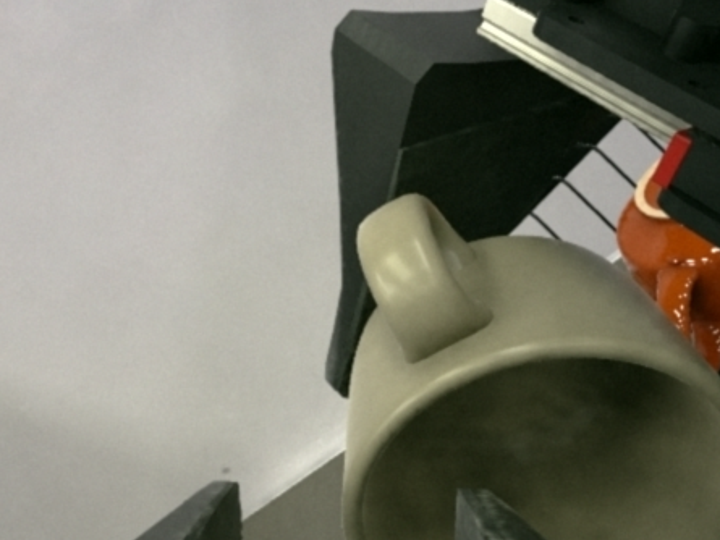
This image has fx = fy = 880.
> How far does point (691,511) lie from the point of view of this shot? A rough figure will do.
Seen from the camera, point (691,511) lies at a depth of 6 in.
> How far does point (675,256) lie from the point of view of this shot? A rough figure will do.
Seen from the camera, point (675,256) lies at a depth of 14 in.
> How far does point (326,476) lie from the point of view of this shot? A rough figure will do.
Seen from the camera, point (326,476) lies at a depth of 32 in.
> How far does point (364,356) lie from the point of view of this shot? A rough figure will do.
Seen from the camera, point (364,356) lies at a depth of 6 in.
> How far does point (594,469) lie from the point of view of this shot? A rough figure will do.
Seen from the camera, point (594,469) lies at a depth of 7 in.
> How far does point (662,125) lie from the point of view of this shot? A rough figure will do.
Seen from the camera, point (662,125) lies at a depth of 5 in.
